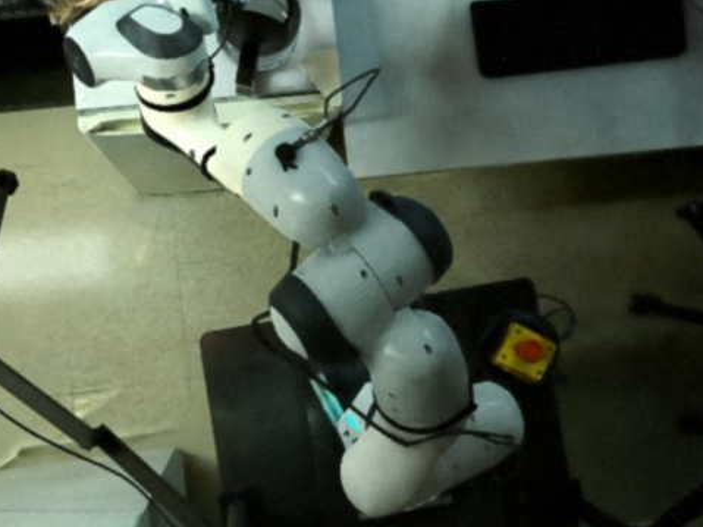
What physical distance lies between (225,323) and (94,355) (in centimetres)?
35.1

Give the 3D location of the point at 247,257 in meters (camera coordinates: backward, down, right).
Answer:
(-2.454, -0.017, -0.283)

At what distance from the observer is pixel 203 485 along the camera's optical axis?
241.3 cm

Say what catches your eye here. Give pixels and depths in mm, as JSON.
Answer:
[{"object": "black keyboard", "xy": [658, 22], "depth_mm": 1850}, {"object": "yellow emergency stop box", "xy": [514, 344], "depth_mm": 1561}]

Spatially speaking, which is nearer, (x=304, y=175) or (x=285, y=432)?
(x=304, y=175)

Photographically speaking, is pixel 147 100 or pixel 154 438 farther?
pixel 154 438

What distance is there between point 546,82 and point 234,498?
3.339ft

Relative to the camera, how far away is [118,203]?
2.421 m

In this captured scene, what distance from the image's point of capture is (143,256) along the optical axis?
2.422m

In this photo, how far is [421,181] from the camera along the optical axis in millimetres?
2520

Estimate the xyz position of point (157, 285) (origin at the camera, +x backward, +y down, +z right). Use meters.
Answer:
(-2.423, 0.057, -0.518)

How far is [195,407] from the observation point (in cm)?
242.0

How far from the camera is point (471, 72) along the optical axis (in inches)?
71.92

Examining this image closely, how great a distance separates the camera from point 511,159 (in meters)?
1.827

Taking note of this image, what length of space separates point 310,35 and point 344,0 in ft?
0.630

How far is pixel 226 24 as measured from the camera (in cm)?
141.8

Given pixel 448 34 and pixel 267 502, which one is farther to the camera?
pixel 448 34

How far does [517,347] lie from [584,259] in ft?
3.609
